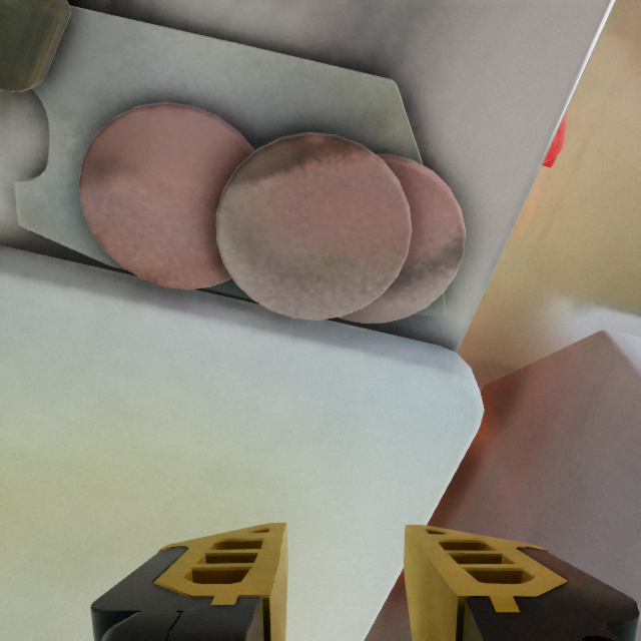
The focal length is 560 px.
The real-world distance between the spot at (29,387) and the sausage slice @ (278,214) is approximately 11.8 centimeters.
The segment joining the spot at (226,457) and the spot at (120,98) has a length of 13.7 centimeters.
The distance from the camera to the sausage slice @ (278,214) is 17.4 centimeters.
